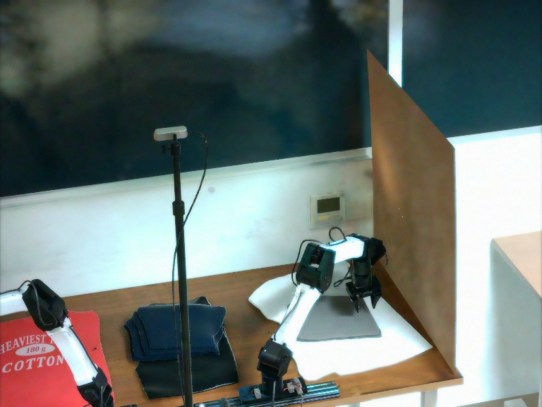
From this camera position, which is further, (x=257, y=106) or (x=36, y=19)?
(x=257, y=106)

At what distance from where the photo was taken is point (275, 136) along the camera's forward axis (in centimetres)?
459.4

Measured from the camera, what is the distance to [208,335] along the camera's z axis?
14.134ft

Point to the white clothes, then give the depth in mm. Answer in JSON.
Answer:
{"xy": [312, 354], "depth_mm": 4274}

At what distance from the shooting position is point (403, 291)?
14.997 feet

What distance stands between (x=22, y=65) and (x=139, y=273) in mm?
840

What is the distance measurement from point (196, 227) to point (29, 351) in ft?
2.313

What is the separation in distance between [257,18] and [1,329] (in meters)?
1.303

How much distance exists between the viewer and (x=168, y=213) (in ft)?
15.053

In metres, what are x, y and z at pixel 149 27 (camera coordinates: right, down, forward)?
(-0.382, -0.551, 4.316)

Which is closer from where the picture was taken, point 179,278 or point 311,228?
point 179,278

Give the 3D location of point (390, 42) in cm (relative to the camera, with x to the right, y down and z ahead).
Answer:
(39.3, -52.8, 451.9)

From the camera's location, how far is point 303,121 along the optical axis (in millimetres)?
4594

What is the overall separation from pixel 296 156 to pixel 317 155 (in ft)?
0.245

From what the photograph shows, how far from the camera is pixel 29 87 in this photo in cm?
431.3

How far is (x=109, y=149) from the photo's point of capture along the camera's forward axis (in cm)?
447.4

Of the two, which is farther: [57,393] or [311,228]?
[311,228]

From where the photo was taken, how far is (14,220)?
4469mm
